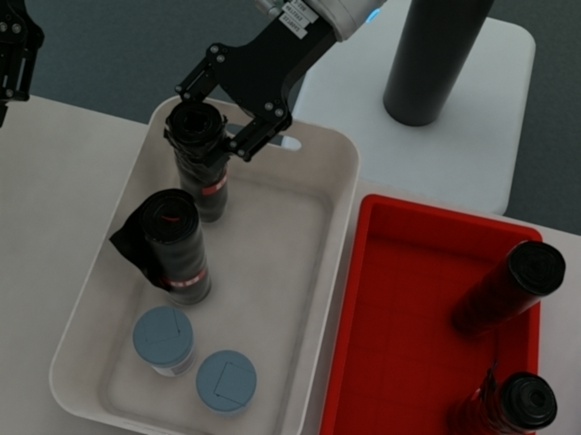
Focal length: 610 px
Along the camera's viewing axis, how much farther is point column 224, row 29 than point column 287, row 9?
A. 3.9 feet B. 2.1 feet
A
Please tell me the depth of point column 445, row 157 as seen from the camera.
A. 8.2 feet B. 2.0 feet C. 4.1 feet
C
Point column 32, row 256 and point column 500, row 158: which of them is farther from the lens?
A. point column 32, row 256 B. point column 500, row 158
B
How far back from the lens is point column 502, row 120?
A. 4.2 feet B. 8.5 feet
A
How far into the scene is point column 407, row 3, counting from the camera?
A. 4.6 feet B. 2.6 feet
A
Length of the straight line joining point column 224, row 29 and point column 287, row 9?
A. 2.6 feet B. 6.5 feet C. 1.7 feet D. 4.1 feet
D
